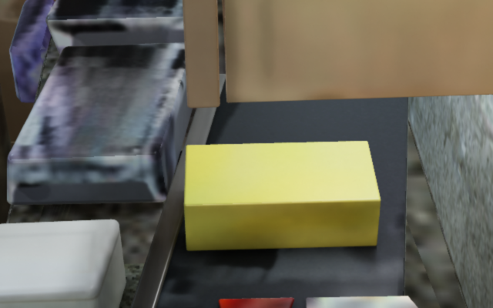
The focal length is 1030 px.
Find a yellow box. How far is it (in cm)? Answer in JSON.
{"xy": [220, 209], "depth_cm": 90.1}
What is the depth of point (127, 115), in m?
1.432
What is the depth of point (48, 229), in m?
1.243
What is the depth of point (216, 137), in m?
1.077
